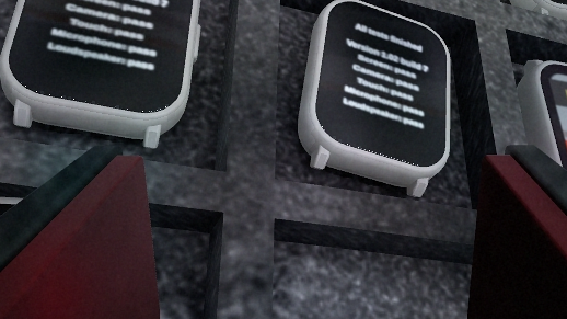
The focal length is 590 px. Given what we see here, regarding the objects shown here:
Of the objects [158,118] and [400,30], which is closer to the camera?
[158,118]

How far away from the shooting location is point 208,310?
116mm

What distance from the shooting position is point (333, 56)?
0.474ft

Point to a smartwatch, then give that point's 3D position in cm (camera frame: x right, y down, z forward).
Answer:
[118,49], at (-3.5, -2.3, 12.7)

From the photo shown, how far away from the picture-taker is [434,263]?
0.14 m

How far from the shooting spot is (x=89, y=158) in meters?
0.07

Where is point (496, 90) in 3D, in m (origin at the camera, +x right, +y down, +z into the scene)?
(0.057, -0.018, 0.156)

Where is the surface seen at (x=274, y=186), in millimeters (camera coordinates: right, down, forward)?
(-2, 6, 123)

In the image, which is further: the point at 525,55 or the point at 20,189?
the point at 525,55

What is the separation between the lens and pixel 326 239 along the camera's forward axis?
131mm

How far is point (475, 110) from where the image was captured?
0.16 metres

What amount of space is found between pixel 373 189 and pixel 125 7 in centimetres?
7.2

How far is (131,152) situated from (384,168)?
0.06m

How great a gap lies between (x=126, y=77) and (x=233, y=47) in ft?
0.09

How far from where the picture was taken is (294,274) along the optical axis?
130 mm

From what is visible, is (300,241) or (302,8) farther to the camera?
(302,8)

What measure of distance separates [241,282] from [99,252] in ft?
0.19

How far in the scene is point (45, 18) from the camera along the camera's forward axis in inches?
4.91
